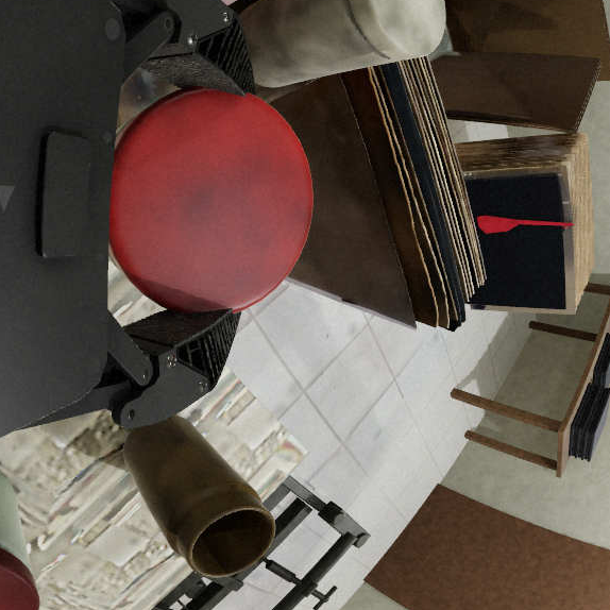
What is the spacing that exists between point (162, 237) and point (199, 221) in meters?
0.016

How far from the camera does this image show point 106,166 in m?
0.074

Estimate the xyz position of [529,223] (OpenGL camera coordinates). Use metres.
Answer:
(0.724, 0.245, -1.192)

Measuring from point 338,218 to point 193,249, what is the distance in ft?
1.723

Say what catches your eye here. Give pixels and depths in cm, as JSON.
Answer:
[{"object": "jar", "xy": [205, 217], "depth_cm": 15.9}]

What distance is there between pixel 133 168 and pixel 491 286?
153.6cm

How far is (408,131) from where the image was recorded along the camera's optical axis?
0.491m

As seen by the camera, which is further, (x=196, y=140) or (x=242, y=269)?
(x=242, y=269)

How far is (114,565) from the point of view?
1.292ft

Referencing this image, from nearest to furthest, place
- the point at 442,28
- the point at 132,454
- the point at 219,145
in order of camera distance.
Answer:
the point at 219,145 < the point at 442,28 < the point at 132,454

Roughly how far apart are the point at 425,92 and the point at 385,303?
1.168ft

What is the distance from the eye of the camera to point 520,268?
133.8cm

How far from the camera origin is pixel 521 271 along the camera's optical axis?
52.93 inches

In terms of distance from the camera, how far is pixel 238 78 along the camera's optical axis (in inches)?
5.61

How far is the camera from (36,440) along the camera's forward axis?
0.320 metres

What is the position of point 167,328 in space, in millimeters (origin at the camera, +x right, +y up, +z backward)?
(-50, -10, -146)

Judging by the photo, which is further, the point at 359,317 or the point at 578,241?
the point at 359,317

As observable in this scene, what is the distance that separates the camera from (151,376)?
122 mm
